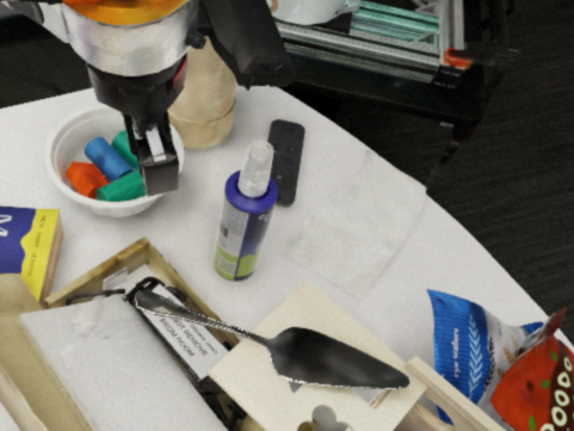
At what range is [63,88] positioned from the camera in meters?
1.834

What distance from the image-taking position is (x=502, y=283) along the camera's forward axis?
2.434 feet

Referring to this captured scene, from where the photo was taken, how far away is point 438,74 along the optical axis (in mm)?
902

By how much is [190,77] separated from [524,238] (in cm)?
141.8

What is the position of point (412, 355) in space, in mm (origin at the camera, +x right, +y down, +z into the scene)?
(134, 151, 662)

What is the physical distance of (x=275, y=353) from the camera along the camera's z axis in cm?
48.9

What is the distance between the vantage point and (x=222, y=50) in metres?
0.408

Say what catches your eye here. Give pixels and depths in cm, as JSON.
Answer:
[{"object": "white cloth", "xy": [323, 241], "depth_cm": 72.6}, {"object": "red snack bag", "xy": [551, 388], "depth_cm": 57.2}, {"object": "white foam sheet", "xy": [136, 404], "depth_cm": 49.8}]

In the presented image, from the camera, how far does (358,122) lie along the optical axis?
6.511 feet

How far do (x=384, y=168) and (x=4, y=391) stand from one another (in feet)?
1.797

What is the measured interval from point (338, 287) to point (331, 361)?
212mm

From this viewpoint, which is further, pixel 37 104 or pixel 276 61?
pixel 37 104

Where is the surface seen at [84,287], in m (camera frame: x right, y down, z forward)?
(-0.203, 0.072, 0.590)

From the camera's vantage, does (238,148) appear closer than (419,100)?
Yes

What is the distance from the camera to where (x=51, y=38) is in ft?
6.399

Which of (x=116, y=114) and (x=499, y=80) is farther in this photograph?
(x=499, y=80)

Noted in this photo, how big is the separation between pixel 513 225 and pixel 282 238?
131.6 cm

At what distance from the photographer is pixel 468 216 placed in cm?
183.8
